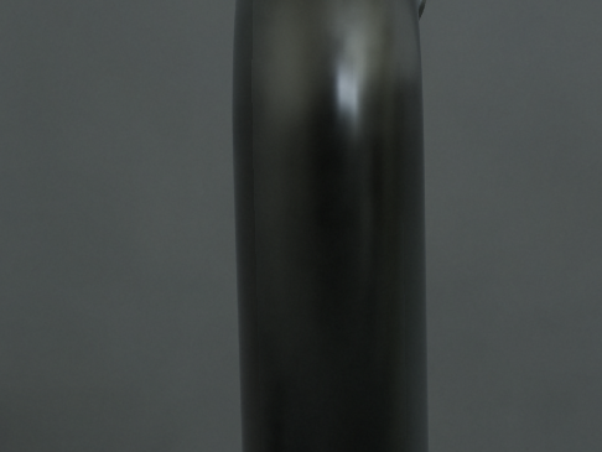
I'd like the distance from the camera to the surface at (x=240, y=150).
6.1 centimeters
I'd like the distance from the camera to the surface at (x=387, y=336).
5.9 centimeters
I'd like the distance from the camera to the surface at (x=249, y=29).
6.1 centimeters
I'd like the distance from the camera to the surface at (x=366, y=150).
5.7 centimeters
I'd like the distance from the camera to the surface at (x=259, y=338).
6.0 centimeters
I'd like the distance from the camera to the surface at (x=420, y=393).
6.2 centimeters
